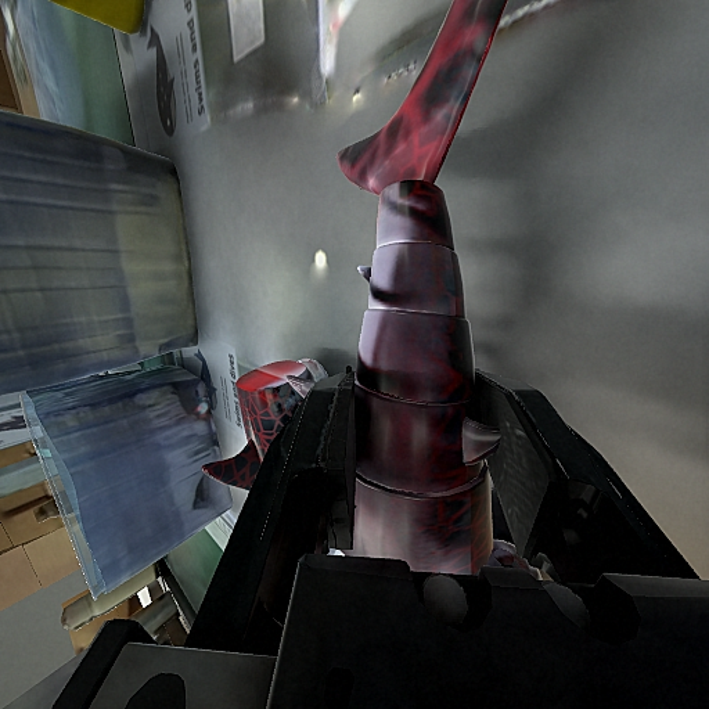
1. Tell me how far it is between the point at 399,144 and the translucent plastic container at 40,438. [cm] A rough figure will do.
36
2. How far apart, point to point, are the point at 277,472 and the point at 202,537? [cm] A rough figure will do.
78
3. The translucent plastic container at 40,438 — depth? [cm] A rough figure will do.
26
